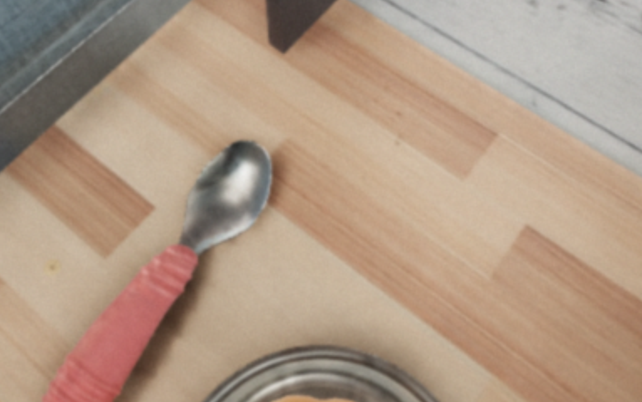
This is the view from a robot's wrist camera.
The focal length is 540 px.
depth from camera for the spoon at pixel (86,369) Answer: Around 0.185m.
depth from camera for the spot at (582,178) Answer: Around 0.235m.
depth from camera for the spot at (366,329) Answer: Around 0.209m.
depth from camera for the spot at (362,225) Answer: Around 0.225m.
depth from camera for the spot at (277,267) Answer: Around 0.218m.
